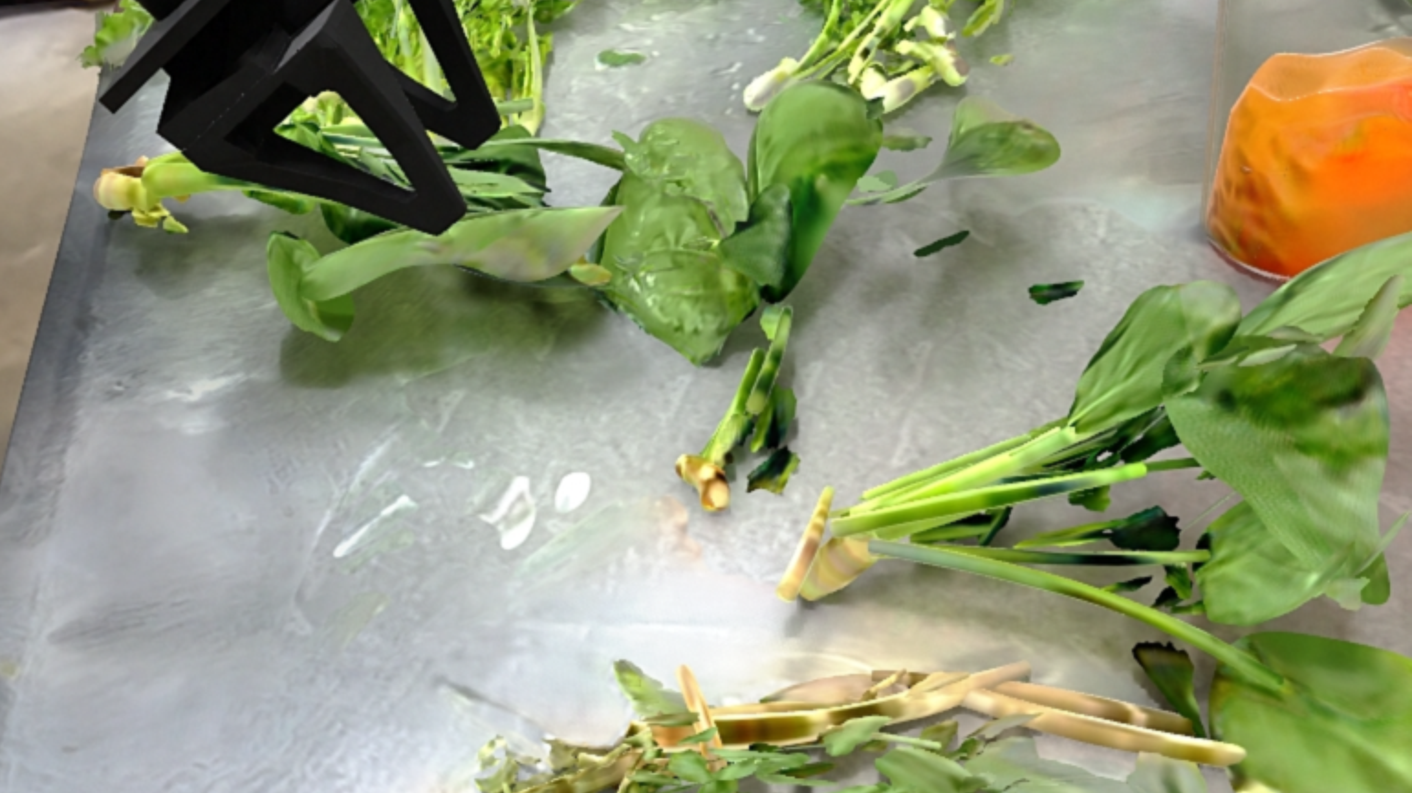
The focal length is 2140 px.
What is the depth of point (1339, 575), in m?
0.543
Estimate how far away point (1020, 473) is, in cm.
64.6
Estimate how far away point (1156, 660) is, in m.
0.600
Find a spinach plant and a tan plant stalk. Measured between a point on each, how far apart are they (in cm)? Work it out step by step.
Spinach plant: pixel (1260, 391), depth ~ 56.4 cm
Tan plant stalk: pixel (735, 727), depth ~ 59.5 cm
Gap in the image plane ~ 16.3 cm
Depth gap = 59.5 - 56.4 = 3.1 cm
Distance = sqrt(gap in the image plane**2 + depth gap**2) = sqrt(16.3**2 + 3.1**2) = 16.6 cm
